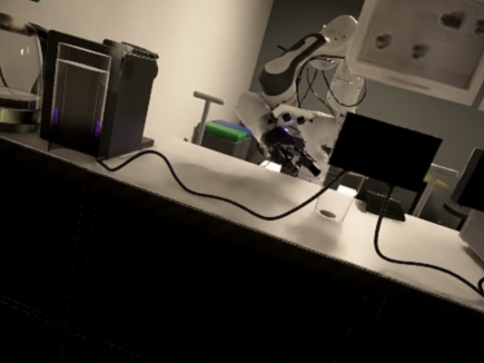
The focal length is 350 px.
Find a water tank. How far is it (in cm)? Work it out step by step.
Location: (82, 110)
Endpoints: (70, 161), (85, 49)
Size in the image = √((85 - 70)² + (161 - 49)²) = 113 px
True size ≈ 22.2 cm
Depth = focal length · true size / size in the image = 350 · 22.2 / 113 = 68.8 cm
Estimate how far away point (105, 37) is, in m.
1.565
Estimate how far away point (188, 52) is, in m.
2.467
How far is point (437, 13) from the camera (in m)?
0.500
